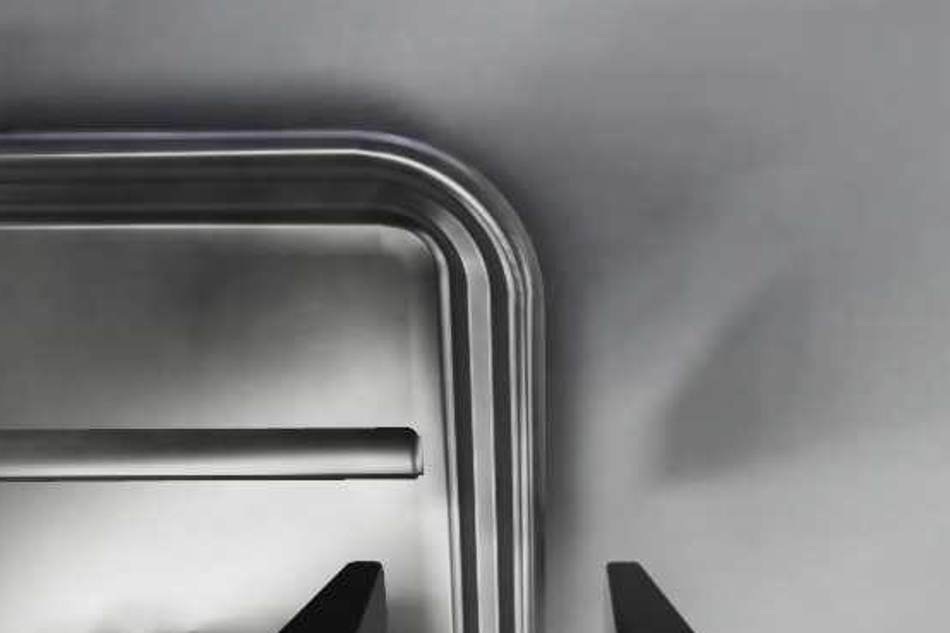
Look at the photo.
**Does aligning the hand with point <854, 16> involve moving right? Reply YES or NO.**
YES.

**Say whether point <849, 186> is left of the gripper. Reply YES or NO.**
NO.

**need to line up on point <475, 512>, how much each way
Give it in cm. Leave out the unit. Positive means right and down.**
[-0.3, -0.7]

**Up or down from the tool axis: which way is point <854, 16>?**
up

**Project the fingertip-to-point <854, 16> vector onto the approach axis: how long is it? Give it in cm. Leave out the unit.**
2.3

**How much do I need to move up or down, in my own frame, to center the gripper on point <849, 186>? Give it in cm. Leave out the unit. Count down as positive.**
-4.7

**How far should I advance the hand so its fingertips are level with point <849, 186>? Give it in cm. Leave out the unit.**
2.1

